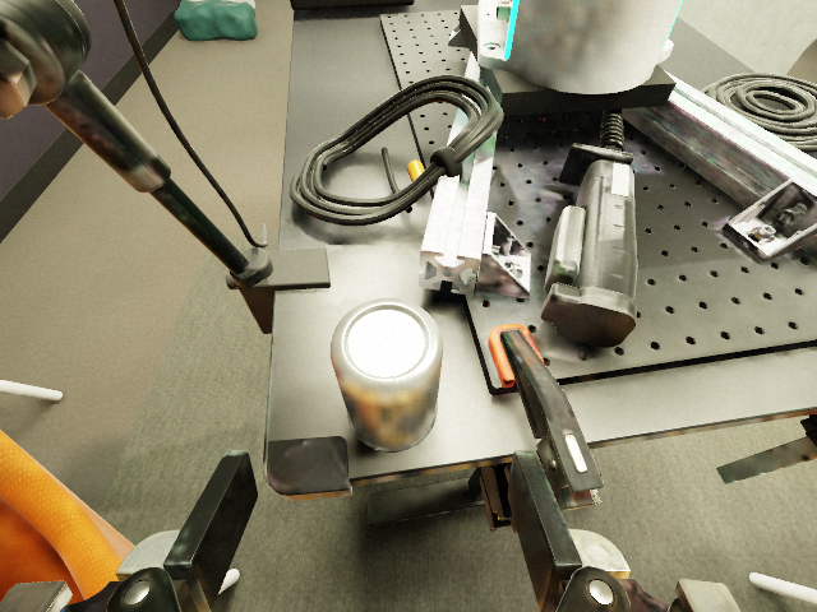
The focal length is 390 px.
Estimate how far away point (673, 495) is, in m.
1.05
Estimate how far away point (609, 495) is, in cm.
104.9
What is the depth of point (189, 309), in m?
1.40
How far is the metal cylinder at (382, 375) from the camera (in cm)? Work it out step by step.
Actual span ≈ 4.8 cm
Endpoints: (336, 375), (440, 375)
Span in the image = 440 - 336 = 104 px
Distance from the camera = focal length × actual span / span in the image = 390 × 4.8 / 104 = 18.0 cm
